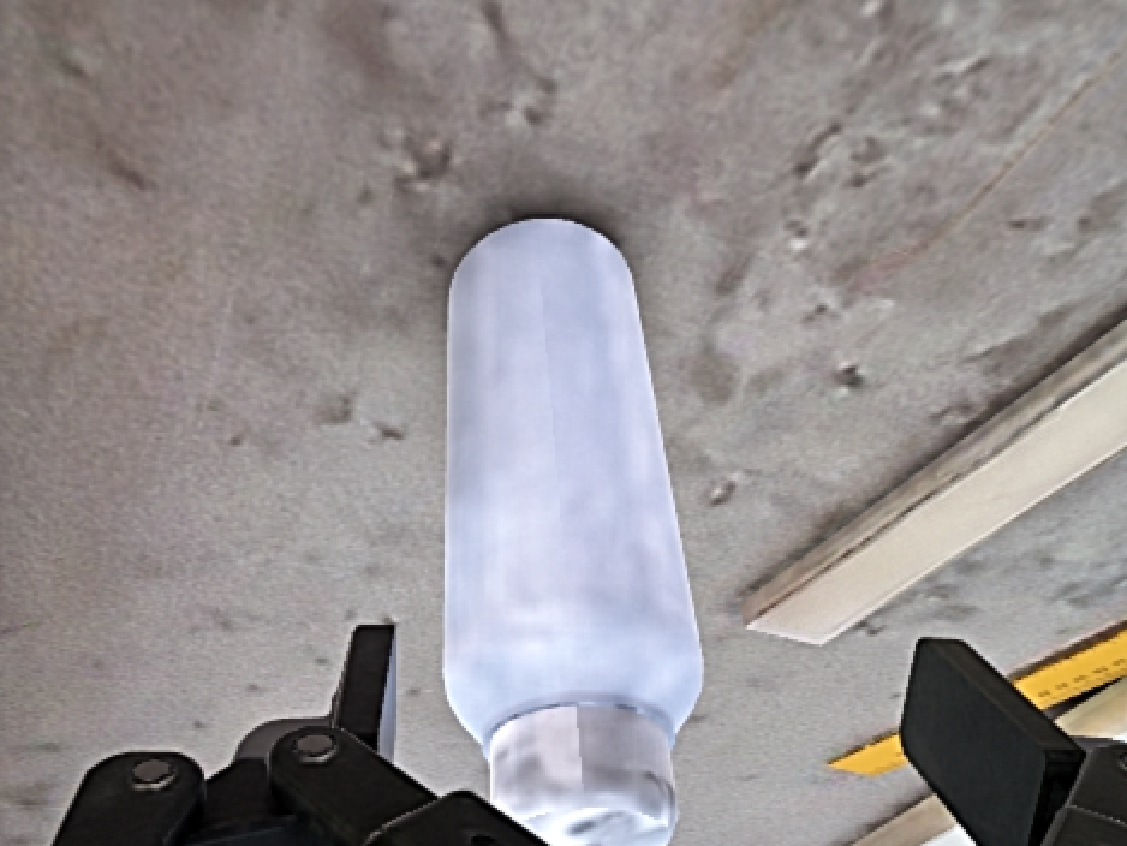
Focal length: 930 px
Query: how wide the white bottle at pixel (594,469) is? Report lengths in centimeters.
Result: 5.2 cm
